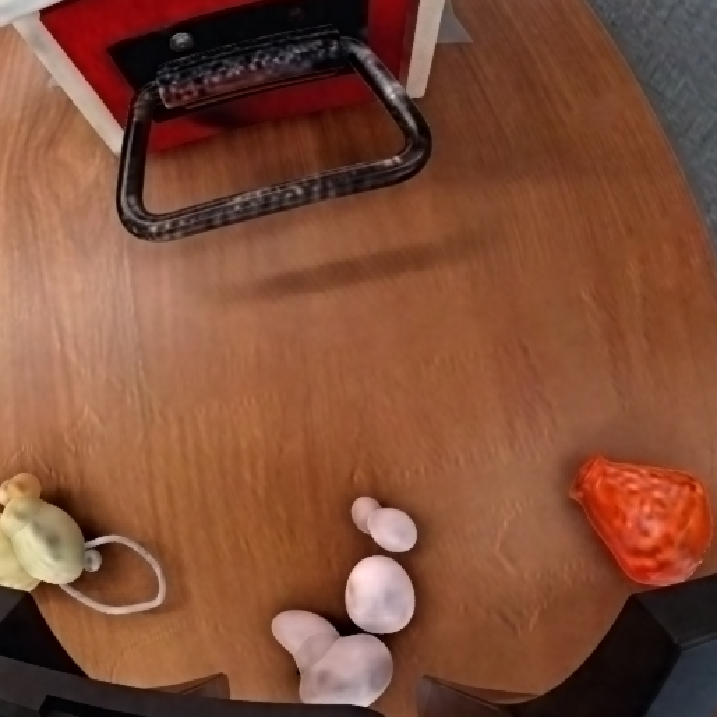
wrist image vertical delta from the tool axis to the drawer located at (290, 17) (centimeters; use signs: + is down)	-20.8
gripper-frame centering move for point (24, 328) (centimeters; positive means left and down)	12.6, -10.5
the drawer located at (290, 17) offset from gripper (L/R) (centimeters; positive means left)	1.2
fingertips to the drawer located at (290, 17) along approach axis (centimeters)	4.1
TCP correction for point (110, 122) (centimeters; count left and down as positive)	8.4, -18.6
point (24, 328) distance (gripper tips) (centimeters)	17.8
